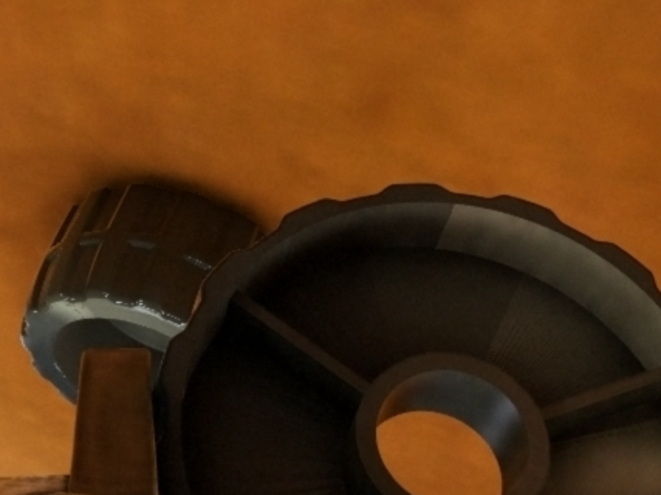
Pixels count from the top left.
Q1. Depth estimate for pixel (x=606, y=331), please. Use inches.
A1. 6.7 in

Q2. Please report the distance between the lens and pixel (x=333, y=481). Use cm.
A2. 15.5 cm

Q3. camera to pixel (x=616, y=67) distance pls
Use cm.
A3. 27.2 cm

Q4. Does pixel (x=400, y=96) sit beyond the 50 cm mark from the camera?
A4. no

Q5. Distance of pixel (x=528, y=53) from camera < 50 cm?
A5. yes

